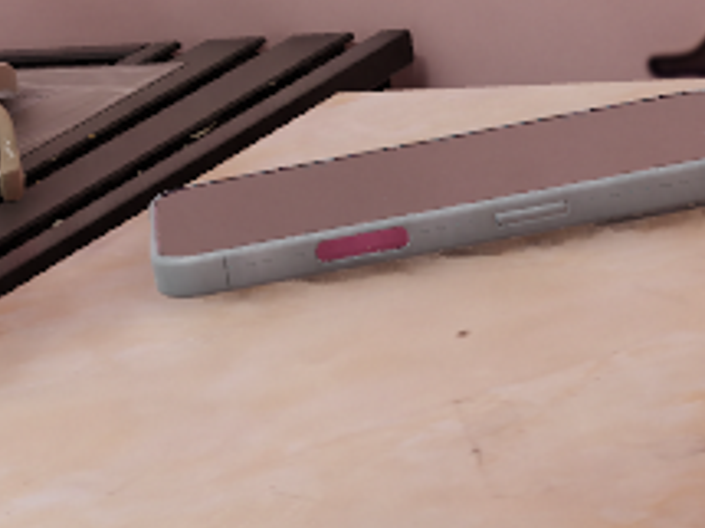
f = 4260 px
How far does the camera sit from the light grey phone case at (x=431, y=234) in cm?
Depth: 101.9 centimeters.

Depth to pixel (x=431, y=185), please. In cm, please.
Roughly 104.5 centimeters from the viewpoint.

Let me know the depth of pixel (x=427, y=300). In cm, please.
Looks like 99.0 centimeters.

